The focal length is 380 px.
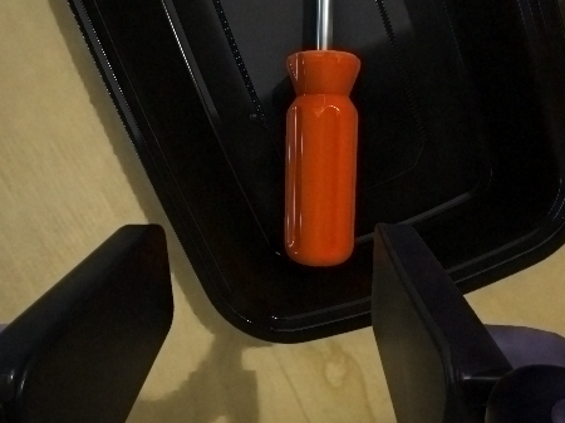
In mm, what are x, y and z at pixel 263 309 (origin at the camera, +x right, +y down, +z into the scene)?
(-7, 39, 157)

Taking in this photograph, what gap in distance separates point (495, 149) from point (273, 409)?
17.2 centimetres

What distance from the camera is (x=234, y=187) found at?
17.9 cm

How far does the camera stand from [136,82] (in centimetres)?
14.2

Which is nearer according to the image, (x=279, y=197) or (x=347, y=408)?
(x=279, y=197)

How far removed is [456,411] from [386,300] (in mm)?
25

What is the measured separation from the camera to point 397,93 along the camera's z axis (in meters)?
0.161

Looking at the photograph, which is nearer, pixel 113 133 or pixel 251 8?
pixel 251 8

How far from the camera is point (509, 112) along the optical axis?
140 millimetres

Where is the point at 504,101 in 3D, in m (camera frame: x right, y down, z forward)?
(0.087, -0.044, 0.141)

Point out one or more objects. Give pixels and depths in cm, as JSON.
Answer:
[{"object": "orange screwdriver", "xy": [324, 101], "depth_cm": 14.1}]

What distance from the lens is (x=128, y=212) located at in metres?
0.195

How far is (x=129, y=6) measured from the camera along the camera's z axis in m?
0.150

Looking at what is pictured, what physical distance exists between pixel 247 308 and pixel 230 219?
0.127 ft

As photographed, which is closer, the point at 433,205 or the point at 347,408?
the point at 433,205

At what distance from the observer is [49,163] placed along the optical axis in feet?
0.638

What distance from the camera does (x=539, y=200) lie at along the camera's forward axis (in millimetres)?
138

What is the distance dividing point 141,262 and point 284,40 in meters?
0.133
